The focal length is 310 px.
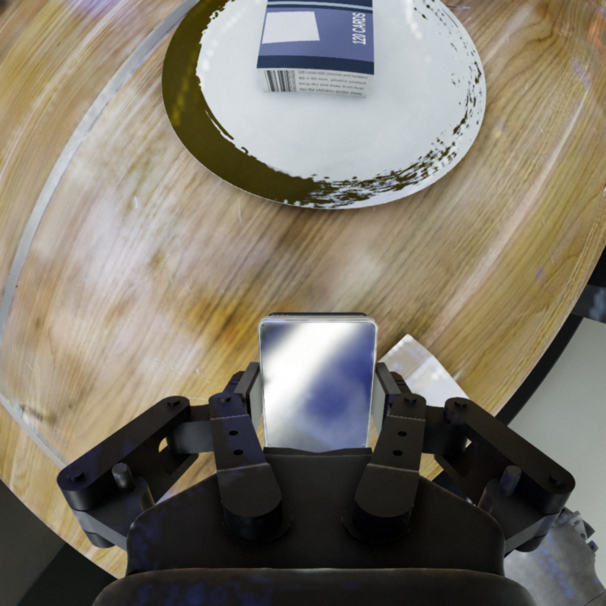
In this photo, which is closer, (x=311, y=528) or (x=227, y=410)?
(x=311, y=528)

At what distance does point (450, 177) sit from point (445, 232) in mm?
45

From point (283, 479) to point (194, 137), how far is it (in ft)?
0.723

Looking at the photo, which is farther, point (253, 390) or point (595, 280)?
point (595, 280)

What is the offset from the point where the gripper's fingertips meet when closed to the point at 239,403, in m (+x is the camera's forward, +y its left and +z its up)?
(-0.044, 0.029, 0.004)

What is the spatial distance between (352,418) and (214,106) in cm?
23.2

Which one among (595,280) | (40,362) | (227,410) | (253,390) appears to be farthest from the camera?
(595,280)

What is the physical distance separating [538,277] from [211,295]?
27.6cm

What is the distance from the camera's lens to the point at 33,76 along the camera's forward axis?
19.1cm

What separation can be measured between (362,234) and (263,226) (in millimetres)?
72

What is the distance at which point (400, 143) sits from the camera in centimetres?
20.2

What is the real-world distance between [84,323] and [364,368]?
0.807 ft

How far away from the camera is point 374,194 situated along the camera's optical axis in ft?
0.655

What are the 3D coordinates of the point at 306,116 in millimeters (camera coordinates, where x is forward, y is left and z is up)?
(202, -2, 138)

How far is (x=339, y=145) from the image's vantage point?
0.205 m

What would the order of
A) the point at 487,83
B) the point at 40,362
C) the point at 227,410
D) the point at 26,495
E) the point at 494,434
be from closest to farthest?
the point at 494,434, the point at 227,410, the point at 487,83, the point at 40,362, the point at 26,495

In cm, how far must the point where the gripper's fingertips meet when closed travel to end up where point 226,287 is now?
11.3

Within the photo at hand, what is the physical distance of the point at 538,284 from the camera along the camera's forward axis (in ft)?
0.719

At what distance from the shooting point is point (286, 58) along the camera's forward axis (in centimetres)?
16.1

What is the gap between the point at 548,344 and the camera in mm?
228

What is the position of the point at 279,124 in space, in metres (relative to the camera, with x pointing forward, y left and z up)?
(0.203, 0.017, 0.131)

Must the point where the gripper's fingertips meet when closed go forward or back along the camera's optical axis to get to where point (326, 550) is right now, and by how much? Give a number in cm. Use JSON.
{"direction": "back", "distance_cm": 10.2}

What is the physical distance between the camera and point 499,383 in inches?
9.22

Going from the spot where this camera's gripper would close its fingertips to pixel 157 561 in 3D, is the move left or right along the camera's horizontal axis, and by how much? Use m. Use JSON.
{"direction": "left", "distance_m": 0.034}

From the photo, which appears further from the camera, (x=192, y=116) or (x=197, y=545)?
(x=192, y=116)

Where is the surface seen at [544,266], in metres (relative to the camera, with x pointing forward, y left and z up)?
(0.216, -0.213, 0.033)

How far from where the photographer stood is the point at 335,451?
8.1 centimetres
